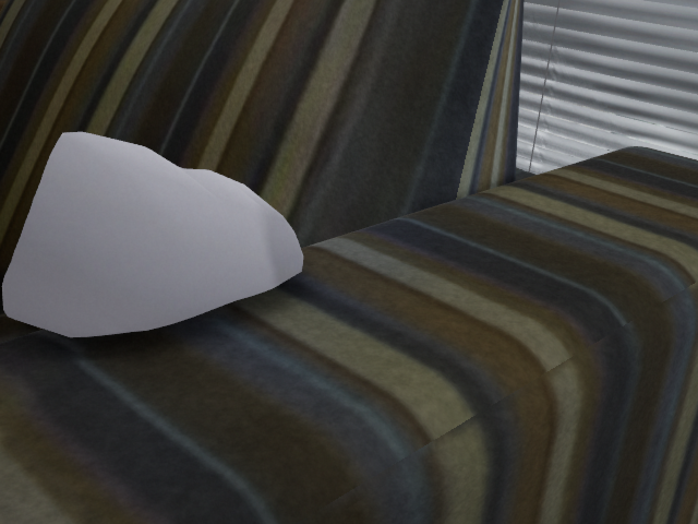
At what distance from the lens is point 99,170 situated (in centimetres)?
27.8

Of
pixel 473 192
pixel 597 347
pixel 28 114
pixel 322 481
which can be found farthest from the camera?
pixel 28 114

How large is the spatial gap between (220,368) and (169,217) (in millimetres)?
55

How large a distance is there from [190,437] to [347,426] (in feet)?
0.160

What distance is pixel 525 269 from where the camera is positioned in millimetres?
381

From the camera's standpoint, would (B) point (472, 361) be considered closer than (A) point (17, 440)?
No

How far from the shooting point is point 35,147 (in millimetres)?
684

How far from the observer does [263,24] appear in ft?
1.878

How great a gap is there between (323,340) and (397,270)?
0.075 m

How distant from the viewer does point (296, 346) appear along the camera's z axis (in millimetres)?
303

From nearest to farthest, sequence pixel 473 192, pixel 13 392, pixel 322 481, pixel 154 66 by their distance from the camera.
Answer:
1. pixel 322 481
2. pixel 13 392
3. pixel 473 192
4. pixel 154 66

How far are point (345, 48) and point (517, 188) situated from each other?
14.0 centimetres

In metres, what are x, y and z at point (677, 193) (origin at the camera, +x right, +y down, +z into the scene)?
(0.201, -0.042, 0.502)

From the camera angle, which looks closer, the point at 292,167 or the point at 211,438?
the point at 211,438

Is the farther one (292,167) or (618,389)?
(292,167)

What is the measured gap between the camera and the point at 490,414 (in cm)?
28.8

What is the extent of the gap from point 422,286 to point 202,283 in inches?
4.10

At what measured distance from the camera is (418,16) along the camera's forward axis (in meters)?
0.499

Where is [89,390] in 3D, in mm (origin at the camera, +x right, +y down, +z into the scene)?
(-85, 42, 269)

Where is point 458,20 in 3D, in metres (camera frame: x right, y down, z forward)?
(0.065, -0.143, 0.487)

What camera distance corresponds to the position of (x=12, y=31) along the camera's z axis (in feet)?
2.495

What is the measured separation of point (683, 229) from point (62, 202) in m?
0.322

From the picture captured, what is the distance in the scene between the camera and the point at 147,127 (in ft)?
1.987
